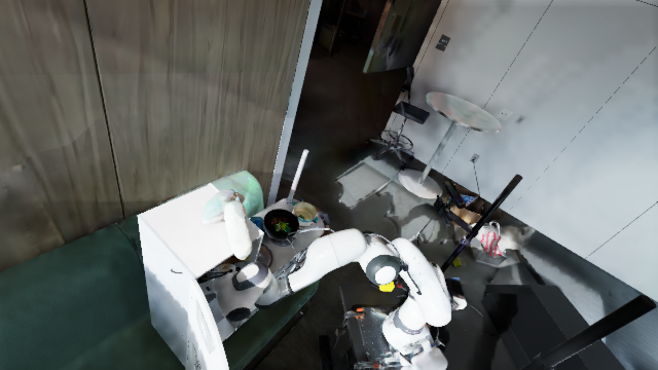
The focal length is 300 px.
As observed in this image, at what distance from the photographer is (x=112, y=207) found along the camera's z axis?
1.297 meters

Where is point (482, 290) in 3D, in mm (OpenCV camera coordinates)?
(898, 616, 1760)

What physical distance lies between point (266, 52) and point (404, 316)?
1378 millimetres

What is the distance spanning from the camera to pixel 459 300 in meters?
1.592

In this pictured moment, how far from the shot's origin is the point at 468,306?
1.636 meters

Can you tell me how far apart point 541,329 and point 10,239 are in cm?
230.8

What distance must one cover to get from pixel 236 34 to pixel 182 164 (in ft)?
2.177

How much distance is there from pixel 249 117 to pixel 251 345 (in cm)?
118.0

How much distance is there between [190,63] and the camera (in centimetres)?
121.4

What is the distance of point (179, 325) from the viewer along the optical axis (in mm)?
1093

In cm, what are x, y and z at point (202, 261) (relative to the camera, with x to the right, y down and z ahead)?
(-36.3, 21.9, 86.1)

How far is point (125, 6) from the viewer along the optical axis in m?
0.936

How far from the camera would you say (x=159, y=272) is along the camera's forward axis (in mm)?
990

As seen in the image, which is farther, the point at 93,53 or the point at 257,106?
the point at 257,106

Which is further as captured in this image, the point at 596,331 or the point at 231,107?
the point at 231,107

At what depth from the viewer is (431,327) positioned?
1.474 metres

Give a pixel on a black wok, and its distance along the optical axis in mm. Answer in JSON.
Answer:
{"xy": [293, 219], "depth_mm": 1502}

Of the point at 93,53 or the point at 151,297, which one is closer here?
the point at 93,53
